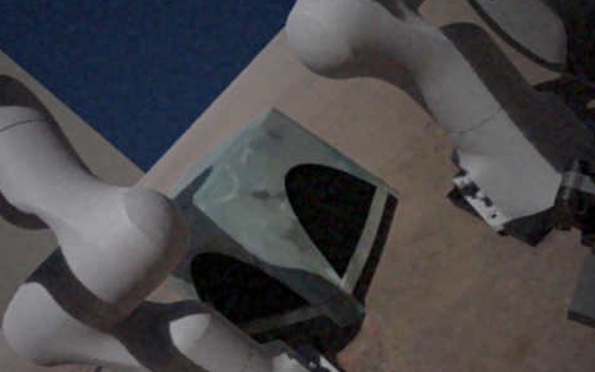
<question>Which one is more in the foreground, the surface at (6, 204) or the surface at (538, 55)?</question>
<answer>surface at (538, 55)</answer>
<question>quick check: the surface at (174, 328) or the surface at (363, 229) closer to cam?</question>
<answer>surface at (174, 328)</answer>
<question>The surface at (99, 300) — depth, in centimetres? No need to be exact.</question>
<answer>60</answer>
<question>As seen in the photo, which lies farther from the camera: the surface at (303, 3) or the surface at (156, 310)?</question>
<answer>surface at (156, 310)</answer>
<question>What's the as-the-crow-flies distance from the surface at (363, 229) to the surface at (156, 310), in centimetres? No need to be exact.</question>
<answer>38</answer>
